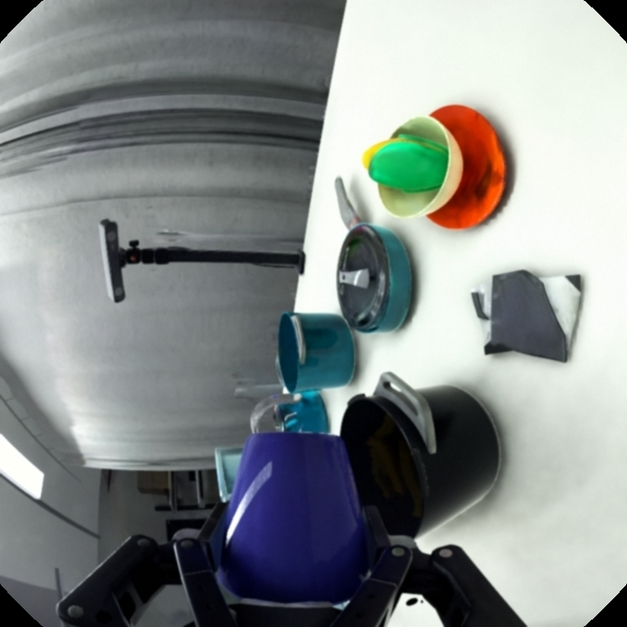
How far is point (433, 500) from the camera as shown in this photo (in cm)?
12.3

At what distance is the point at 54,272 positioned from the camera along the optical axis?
2.579ft

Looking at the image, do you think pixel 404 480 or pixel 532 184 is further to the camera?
pixel 404 480

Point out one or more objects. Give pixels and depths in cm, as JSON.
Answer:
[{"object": "teal pot", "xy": [313, 353], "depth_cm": 34.2}, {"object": "green toy food", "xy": [417, 175], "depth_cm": 17.1}]

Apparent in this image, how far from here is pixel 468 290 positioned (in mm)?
190

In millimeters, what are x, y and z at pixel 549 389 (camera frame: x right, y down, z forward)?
(140, 45, 124)

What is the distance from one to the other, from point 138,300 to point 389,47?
1.134 meters

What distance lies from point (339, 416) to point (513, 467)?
1.004 feet

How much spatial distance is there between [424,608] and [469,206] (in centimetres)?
42.8

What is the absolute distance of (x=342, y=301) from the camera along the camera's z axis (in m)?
0.326

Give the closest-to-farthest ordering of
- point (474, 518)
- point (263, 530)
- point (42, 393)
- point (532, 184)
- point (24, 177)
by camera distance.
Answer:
point (263, 530)
point (532, 184)
point (474, 518)
point (24, 177)
point (42, 393)

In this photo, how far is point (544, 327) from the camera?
0.401 feet

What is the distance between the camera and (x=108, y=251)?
0.430 meters

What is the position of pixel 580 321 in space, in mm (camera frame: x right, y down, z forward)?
(145, 4, 106)

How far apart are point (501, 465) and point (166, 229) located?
3.531ft

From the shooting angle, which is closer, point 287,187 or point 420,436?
point 420,436

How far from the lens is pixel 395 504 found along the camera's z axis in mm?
198

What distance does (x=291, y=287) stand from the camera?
1.154 metres
